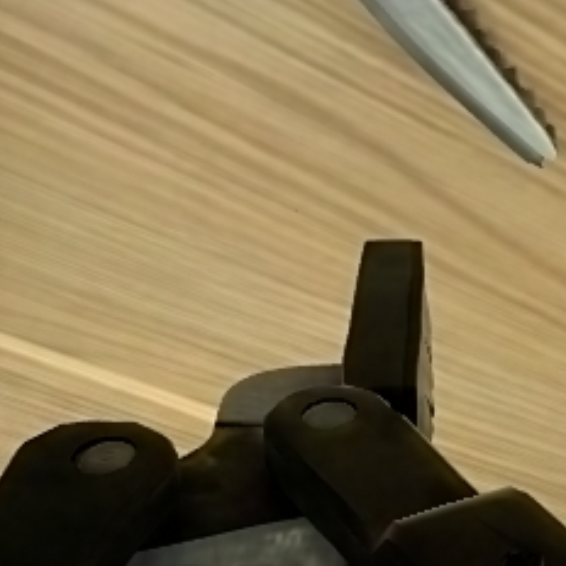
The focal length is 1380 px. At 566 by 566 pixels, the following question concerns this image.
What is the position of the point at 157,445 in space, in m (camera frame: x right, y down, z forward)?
(-0.010, 0.013, 0.117)

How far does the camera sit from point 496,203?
37.4cm

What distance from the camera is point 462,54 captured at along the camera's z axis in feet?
1.021

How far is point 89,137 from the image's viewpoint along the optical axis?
0.366 metres

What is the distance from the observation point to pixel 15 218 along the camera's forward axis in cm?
40.5

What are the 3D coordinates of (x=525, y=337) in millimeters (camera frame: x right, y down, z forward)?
(78, 18, 438)

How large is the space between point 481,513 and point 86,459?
3.5 centimetres

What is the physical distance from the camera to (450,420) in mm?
498

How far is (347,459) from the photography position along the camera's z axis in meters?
0.114

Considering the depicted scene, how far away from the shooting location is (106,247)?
16.33 inches

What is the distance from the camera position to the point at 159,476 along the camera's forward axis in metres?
0.114

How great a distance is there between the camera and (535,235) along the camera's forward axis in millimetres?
386

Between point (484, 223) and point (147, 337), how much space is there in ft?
0.438

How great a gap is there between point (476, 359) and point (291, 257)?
0.274 feet

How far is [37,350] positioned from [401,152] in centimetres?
17.5

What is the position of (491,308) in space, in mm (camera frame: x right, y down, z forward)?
(65, 8, 424)
